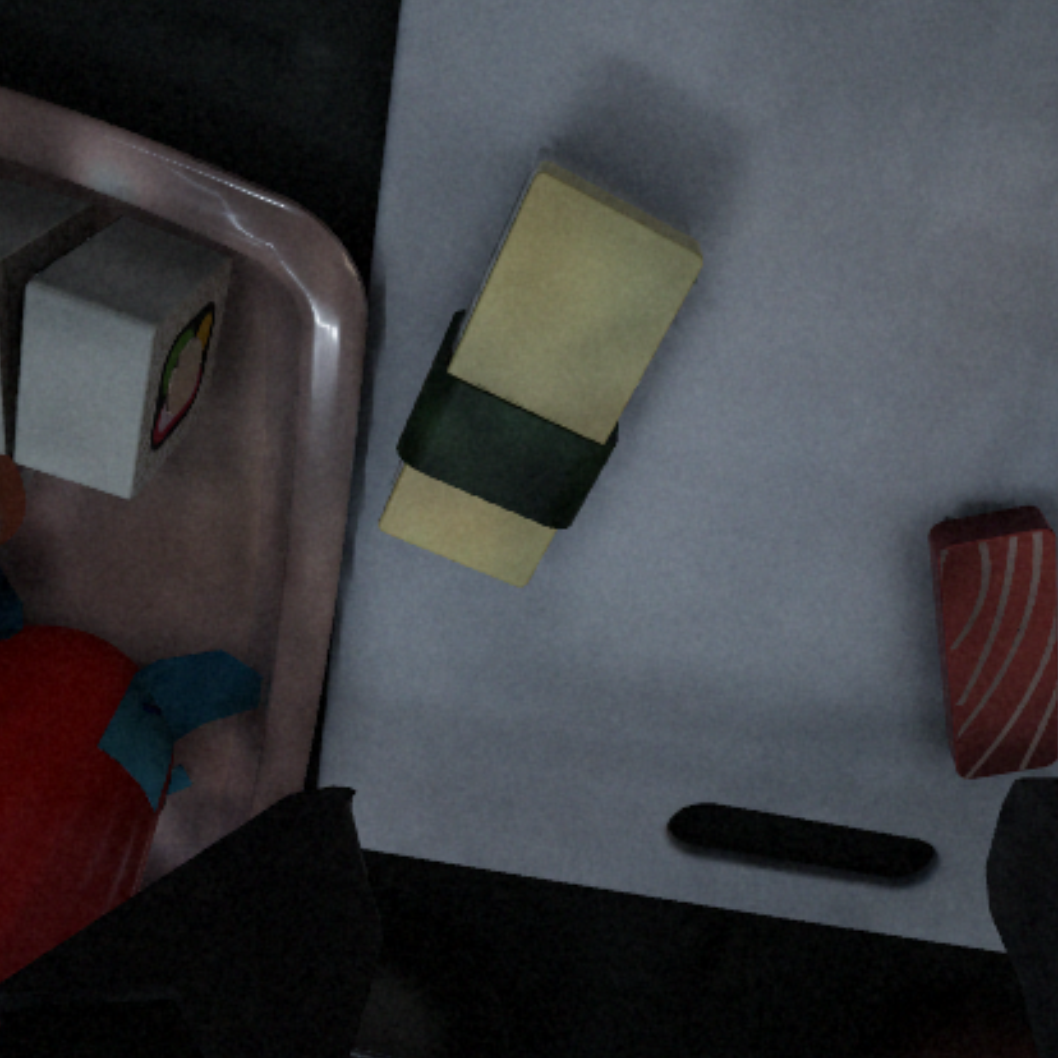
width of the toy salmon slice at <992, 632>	28 mm
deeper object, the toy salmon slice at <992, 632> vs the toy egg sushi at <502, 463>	The toy salmon slice
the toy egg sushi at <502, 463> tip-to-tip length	76 mm
